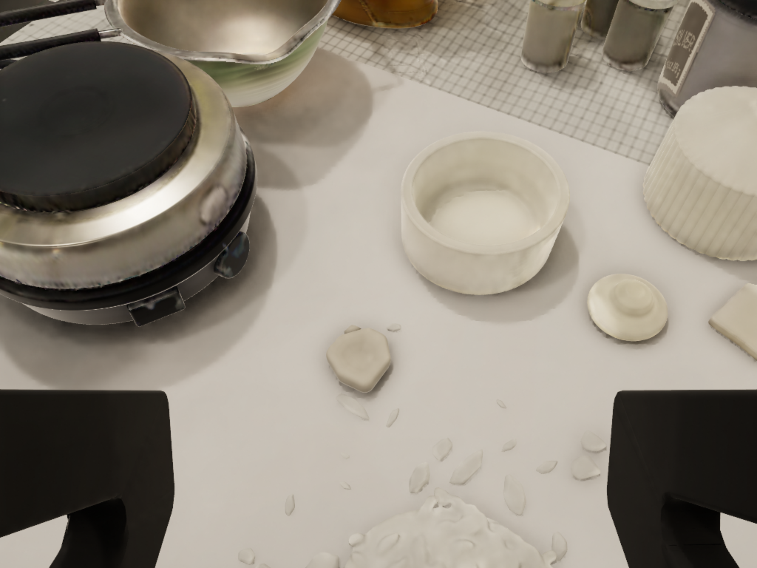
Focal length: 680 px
For the fingers to line up with the small cylindrical container at <647, 20>, the hand should shift 15.3 cm to the right.
The left-right offset of the white round container at <498, 200> with respect to the end effector is 6.0 cm to the right.
In the plane at right angles to the fingers, the tool must move to align with the grey cylindrical container at <554, 38> by 10.2 cm to the right and 9.2 cm up.
